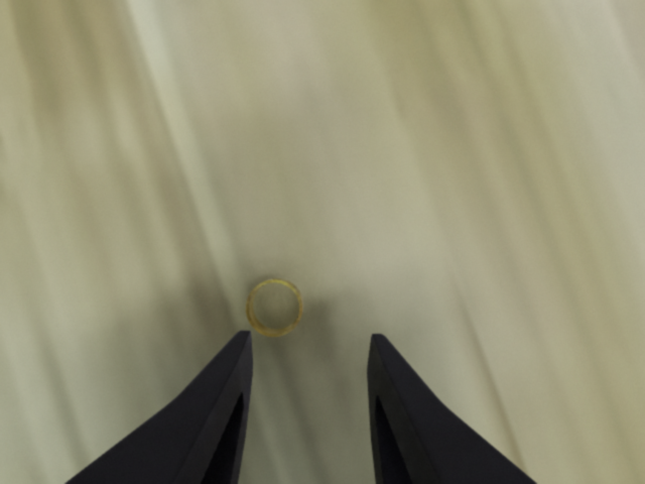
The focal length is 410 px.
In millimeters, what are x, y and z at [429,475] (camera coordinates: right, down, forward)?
(15, 33, 58)

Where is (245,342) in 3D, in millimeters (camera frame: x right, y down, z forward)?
(-18, 23, 96)

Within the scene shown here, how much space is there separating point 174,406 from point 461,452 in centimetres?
4.6

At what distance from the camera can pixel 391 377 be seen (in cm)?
8.1

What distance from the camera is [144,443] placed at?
59 mm

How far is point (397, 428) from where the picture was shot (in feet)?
0.25

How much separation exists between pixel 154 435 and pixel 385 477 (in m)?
0.05

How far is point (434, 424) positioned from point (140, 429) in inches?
1.81

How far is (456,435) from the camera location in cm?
6.4

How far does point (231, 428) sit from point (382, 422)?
0.112 ft

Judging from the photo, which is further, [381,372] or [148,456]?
[381,372]

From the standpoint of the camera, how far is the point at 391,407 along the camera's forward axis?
0.263 ft

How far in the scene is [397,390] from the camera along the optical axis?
0.08 metres

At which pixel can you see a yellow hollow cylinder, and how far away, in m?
(249, 312), 0.140 m

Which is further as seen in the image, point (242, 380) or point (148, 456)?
point (242, 380)

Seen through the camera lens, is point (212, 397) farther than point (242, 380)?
No

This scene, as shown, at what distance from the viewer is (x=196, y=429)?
63mm

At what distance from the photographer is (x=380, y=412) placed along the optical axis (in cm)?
9.6
